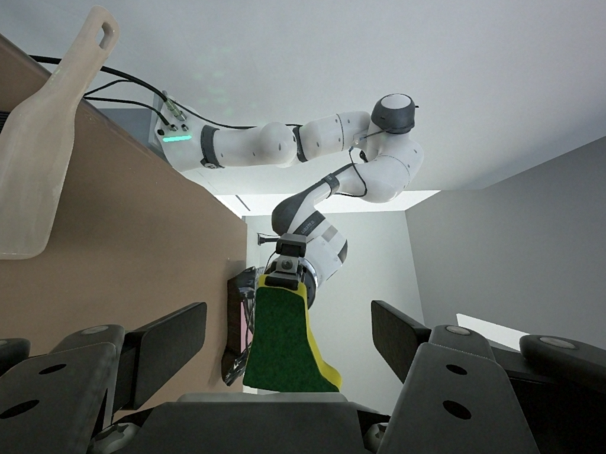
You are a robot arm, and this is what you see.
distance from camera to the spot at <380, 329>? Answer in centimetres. 8.0 centimetres
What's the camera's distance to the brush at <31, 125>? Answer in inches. 6.2 inches
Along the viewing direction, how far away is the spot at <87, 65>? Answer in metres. 0.188 metres
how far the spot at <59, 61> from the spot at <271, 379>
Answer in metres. 0.712 metres
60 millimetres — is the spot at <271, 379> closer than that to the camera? no
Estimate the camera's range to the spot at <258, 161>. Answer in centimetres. 53.7 centimetres
